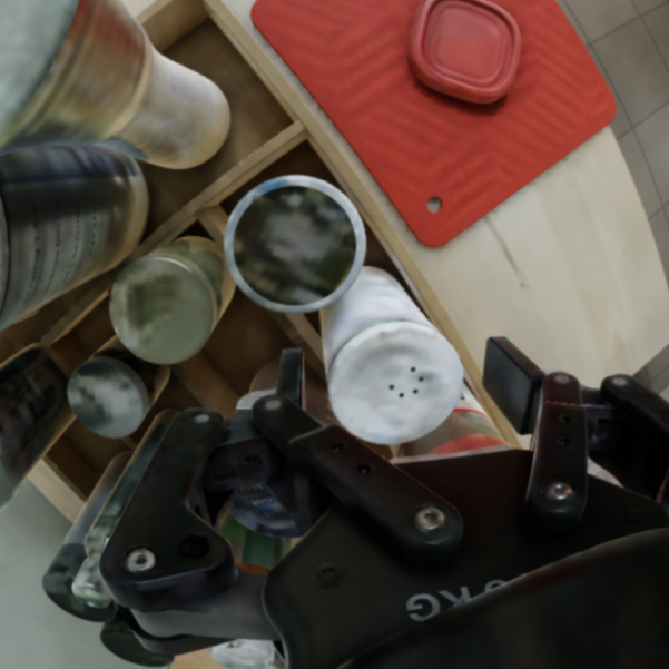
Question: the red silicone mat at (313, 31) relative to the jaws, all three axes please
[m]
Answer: 0.03 m left; 0.15 m up; 0.10 m forward

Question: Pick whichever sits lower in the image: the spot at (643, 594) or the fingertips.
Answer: the spot at (643, 594)

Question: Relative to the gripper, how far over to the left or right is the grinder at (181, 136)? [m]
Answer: 0.09 m left

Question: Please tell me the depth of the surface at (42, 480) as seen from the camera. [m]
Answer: 0.31 m

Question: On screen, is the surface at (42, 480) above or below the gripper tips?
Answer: below

